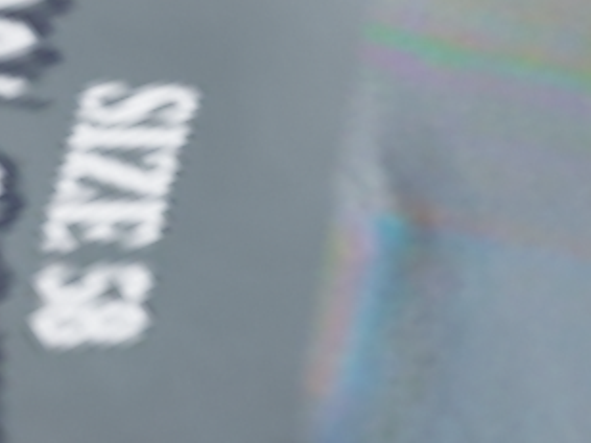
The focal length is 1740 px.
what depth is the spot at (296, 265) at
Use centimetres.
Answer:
I'd estimate 17.0 centimetres.
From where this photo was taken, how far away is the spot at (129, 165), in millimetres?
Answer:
It's 169 millimetres away.
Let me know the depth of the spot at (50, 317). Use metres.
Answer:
0.157 metres, roughly.
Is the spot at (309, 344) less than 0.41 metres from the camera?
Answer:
Yes
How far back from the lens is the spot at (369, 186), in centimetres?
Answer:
Roughly 17.8 centimetres.
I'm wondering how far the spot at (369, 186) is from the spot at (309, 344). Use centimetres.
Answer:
That's roughly 2.1 centimetres.
